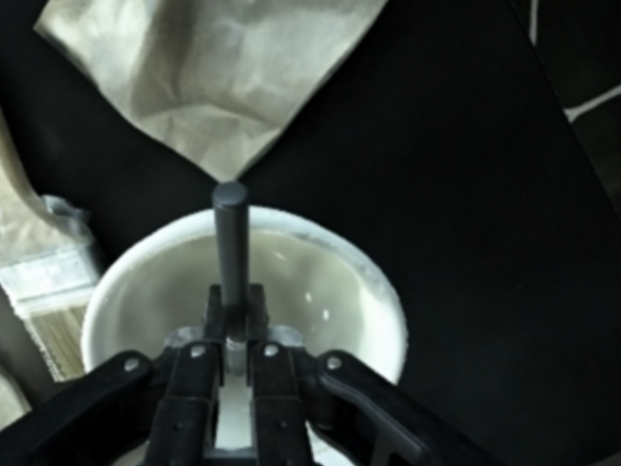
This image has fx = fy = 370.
What's the straight distance from the dark grey pen located at (236, 303) over to point (118, 324)? Round it. Answer in a sentence.
Measured in 3D, the distance from the dark grey pen located at (236, 303) to point (118, 324) is 3 inches.
At what distance from the camera does the paint brush located at (50, 259) appear? Round it. Answer in a sentence.
The paint brush located at (50, 259) lies at roughly 7 inches from the camera.
How far into the scene is the dark grey pen located at (236, 303), counting from the camera? Round it. Answer in a sentence.
The camera's distance to the dark grey pen located at (236, 303) comes out to 5 inches.
